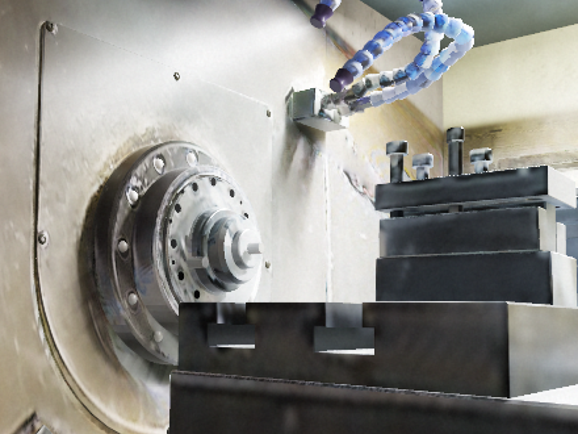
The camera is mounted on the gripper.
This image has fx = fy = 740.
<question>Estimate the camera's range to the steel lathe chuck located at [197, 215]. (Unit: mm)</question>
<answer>approximately 611 mm</answer>
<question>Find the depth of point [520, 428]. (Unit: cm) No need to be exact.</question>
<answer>approximately 23 cm</answer>
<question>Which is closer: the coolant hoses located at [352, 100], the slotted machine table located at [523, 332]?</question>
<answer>the slotted machine table</answer>
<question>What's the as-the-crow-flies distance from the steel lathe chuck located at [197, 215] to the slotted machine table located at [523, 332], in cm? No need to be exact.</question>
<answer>approximately 39 cm</answer>
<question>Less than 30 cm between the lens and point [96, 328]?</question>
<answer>no</answer>
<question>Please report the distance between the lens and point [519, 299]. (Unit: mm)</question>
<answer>approximately 418 mm</answer>
